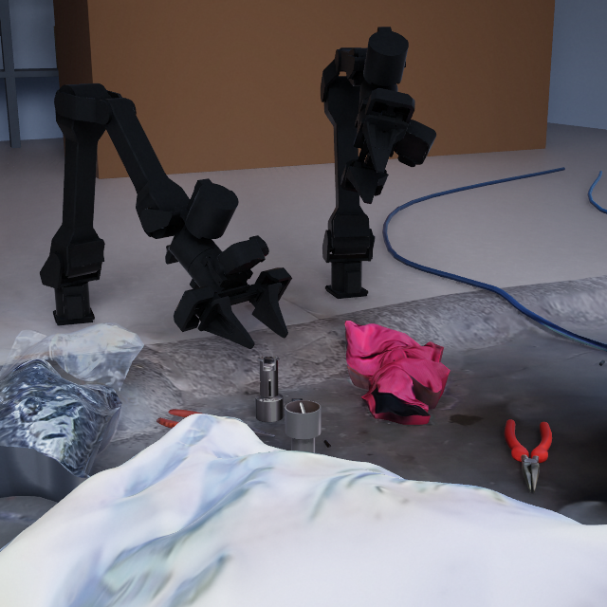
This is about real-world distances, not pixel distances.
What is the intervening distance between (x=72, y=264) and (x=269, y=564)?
3.022 ft

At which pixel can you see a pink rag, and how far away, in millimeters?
[386,352], 1435 millimeters

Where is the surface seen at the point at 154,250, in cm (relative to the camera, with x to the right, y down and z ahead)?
(-33.7, -11.9, 213.7)

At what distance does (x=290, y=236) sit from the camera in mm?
2279

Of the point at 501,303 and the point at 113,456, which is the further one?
the point at 501,303

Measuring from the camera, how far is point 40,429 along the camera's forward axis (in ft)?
3.579

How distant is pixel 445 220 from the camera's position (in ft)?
8.095

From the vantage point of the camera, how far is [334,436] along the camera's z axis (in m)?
1.266

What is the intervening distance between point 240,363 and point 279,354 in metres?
0.073

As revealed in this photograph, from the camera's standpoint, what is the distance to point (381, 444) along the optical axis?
1239mm

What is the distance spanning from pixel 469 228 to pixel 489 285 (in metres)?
0.629

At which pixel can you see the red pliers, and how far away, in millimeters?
[513,444], 1212 millimeters

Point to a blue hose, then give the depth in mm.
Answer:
(516, 305), 1720 mm

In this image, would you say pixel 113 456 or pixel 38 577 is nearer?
pixel 38 577

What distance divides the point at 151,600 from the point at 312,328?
88.1cm

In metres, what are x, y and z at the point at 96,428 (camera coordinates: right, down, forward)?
(-0.254, 0.153, 1.162)

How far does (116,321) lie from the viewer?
5.290 feet

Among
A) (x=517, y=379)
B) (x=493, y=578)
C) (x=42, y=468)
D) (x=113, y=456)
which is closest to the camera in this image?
(x=493, y=578)

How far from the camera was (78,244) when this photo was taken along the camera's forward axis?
1.528 metres

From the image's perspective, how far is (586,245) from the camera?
2.168 meters
